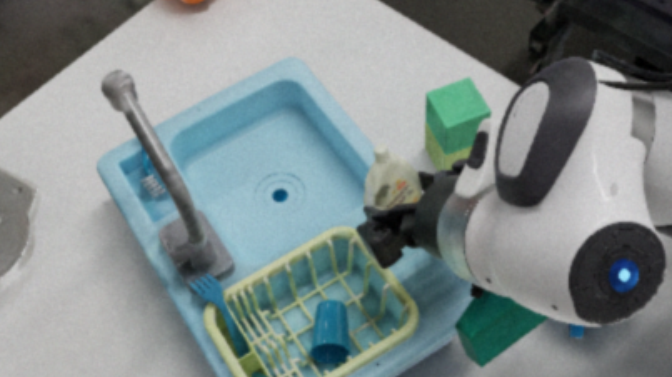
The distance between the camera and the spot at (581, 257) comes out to 24.1 inches.
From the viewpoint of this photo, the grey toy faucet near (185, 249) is 36.9 inches away.
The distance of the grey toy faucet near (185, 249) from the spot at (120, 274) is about 7.6 inches.
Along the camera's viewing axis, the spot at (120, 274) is 43.2 inches out.
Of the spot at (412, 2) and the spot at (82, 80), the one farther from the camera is the spot at (412, 2).
